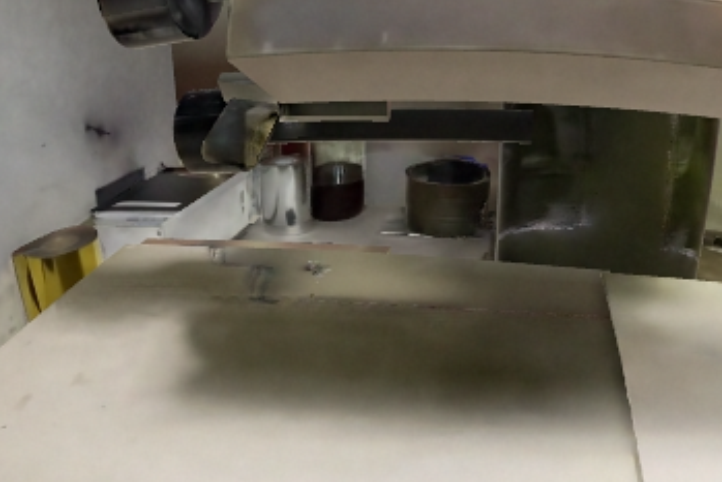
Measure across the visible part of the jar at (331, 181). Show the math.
Physical size: about 5.7 cm
Opposite edges: (310, 181), (363, 181)
Size in the image = 363 - 310 = 53 px
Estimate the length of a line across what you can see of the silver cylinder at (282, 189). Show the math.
Physical size: about 7.7 cm
Opposite edges: (280, 155), (286, 225)
Size in the image = sqrt((286 - 280)^2 + (225 - 155)^2) = 70 px
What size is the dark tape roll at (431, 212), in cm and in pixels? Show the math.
Physical size: about 8.3 cm
Opposite edges: (405, 198), (487, 198)
Size in the image = 487 - 405 = 82 px
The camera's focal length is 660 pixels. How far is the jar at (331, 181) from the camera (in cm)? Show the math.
Depth = focal length * physical size / size in the image = 660 * 5.7 / 53 = 71.0 cm
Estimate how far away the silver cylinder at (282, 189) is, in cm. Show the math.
Depth = focal length * physical size / size in the image = 660 * 7.7 / 70 = 72.6 cm
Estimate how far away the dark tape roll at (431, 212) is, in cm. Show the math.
Depth = focal length * physical size / size in the image = 660 * 8.3 / 82 = 66.8 cm
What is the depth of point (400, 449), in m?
0.193
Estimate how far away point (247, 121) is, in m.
0.161
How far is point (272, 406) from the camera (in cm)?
21.3
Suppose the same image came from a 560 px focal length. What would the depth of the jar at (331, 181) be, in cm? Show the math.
Depth = focal length * physical size / size in the image = 560 * 5.7 / 53 = 60.2 cm
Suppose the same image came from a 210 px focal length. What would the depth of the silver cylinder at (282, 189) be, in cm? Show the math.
Depth = focal length * physical size / size in the image = 210 * 7.7 / 70 = 23.1 cm
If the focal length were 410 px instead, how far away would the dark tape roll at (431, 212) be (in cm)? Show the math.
Depth = focal length * physical size / size in the image = 410 * 8.3 / 82 = 41.5 cm
